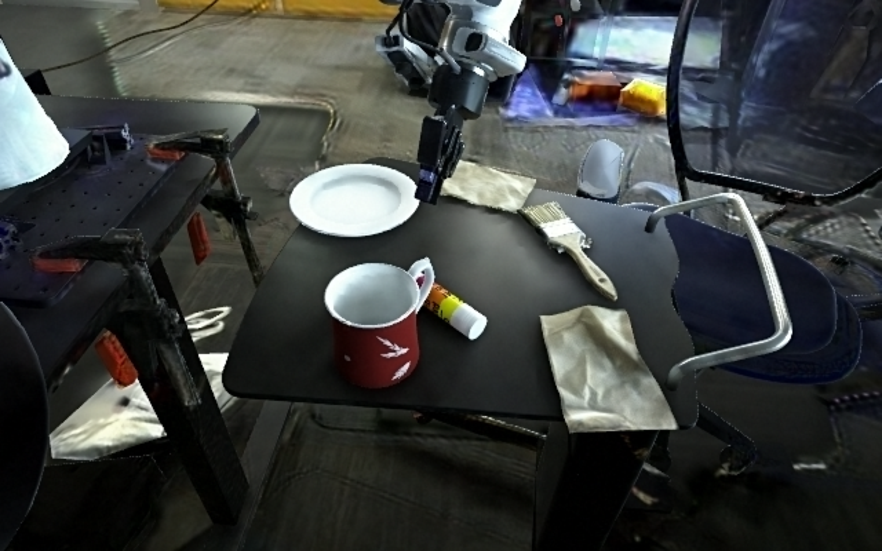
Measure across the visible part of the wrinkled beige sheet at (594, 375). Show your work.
Real size ≈ 10.1 cm
Edges: (556, 385), (644, 363)
Size in pixels = √((644 − 556)² + (385 − 363)²) = 91 px
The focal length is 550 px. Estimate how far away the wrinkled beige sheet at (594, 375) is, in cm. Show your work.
Depth = focal length × real size / size in pixels = 550 × 10.1 / 91 = 61.0 cm
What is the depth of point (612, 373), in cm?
58.9
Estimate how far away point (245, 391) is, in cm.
56.3
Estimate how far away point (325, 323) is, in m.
0.640
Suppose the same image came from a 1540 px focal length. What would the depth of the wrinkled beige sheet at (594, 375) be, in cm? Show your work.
Depth = focal length × real size / size in pixels = 1540 × 10.1 / 91 = 170.9 cm
